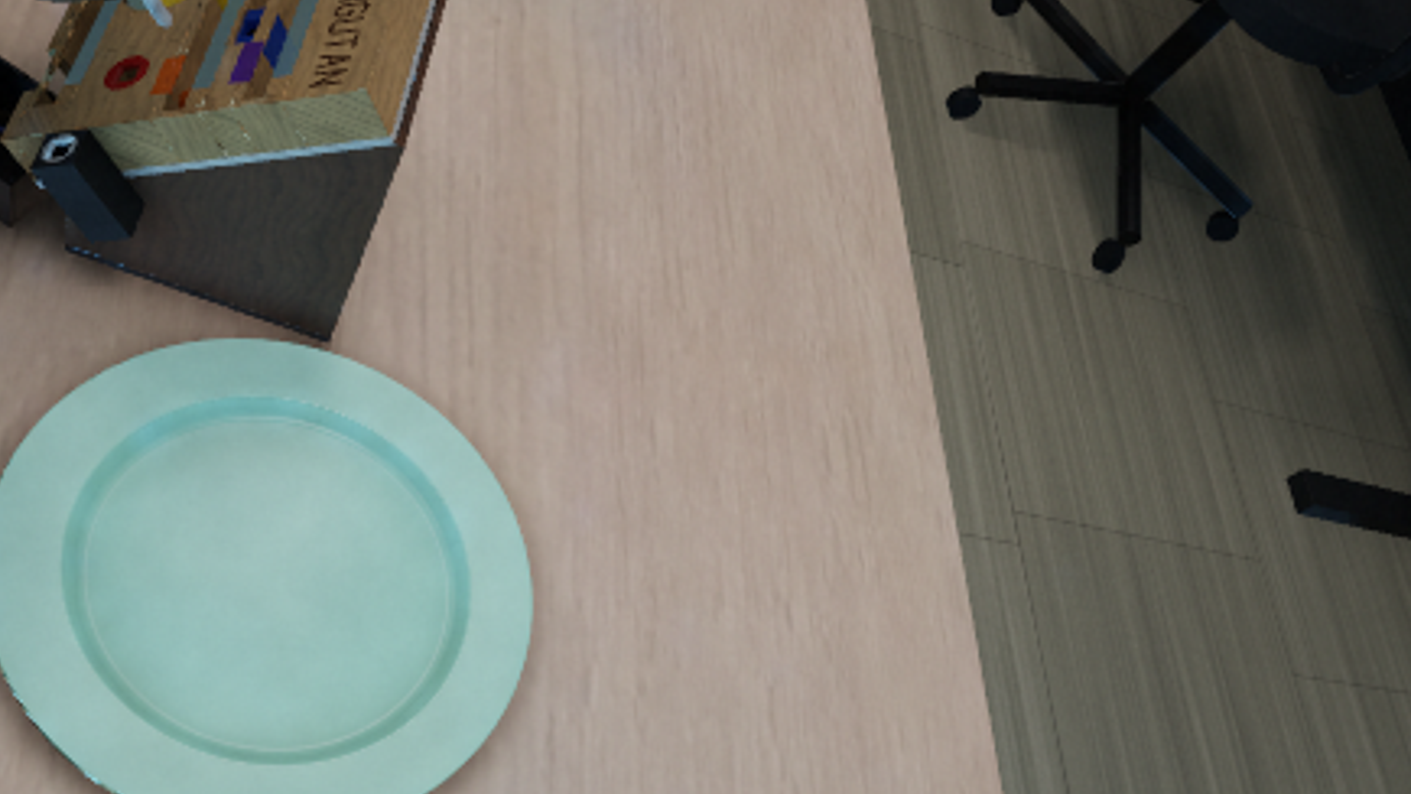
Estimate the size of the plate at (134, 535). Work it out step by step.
Actual span ≈ 24.5 cm
Edge pixels: (65, 397), (444, 777)
Span in pixels = √((444 - 65)² + (777 - 397)²) = 537 px
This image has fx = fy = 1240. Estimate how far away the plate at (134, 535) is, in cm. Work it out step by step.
Distance = focal length · actual span / span in pixels = 1240 · 24.5 / 537 = 56.6 cm
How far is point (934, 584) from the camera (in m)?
0.75
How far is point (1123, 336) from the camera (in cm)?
209.5
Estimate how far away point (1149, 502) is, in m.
1.94
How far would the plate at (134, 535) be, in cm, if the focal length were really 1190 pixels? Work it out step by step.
Distance = focal length · actual span / span in pixels = 1190 · 24.5 / 537 = 54.3 cm
